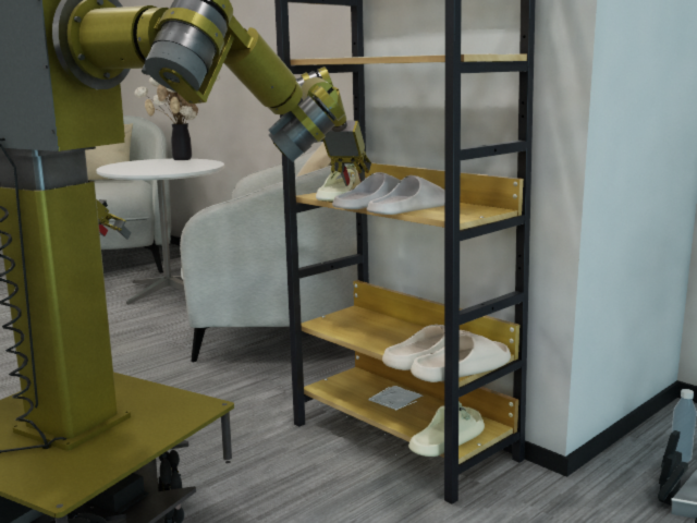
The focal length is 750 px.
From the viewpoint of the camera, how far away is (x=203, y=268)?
258.0 centimetres

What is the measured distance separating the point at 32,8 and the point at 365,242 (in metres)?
1.23

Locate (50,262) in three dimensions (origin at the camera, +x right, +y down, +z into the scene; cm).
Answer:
(-57.3, 0.1, 145.1)

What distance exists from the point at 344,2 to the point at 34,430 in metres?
1.35

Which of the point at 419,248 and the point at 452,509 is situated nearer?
the point at 452,509

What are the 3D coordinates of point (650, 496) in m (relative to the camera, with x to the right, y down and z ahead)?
(0.743, 0.577, 1.854)

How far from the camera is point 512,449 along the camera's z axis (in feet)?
6.63

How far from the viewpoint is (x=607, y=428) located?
2.09 metres

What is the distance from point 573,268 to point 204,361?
1.45 metres

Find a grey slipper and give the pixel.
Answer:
[429, 196]

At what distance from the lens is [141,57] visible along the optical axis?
1267mm

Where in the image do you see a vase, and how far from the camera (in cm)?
(183,145), 358.6 cm

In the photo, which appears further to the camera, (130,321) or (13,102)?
(130,321)

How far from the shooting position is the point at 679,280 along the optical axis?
2.26 metres

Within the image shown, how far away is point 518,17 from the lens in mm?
1807

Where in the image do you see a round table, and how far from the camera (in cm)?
[166, 166], 341.2 cm

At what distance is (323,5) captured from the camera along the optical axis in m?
3.26

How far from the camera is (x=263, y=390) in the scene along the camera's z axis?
2486 millimetres

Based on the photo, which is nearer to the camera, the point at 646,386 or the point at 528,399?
the point at 528,399

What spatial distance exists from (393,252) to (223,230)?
0.63 meters

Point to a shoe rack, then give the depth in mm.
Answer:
[487, 201], 1902 mm
